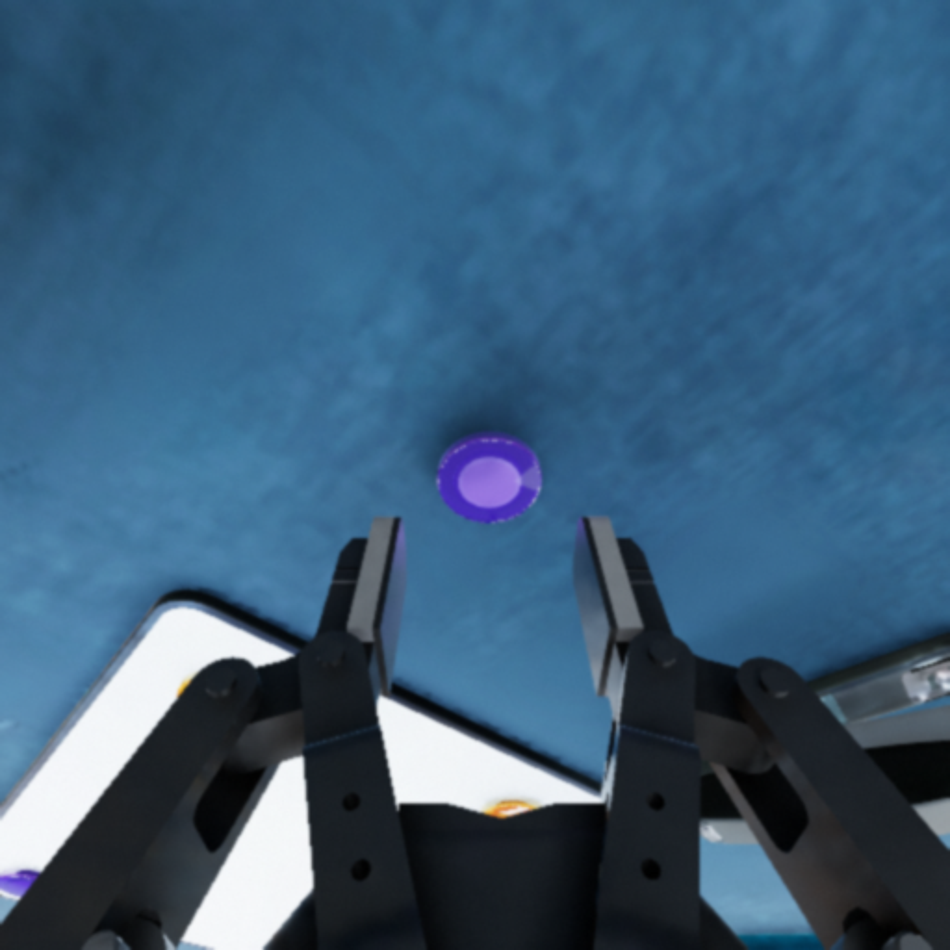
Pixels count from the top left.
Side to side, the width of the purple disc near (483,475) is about 29 millimeters.
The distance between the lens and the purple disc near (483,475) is 170 millimeters.
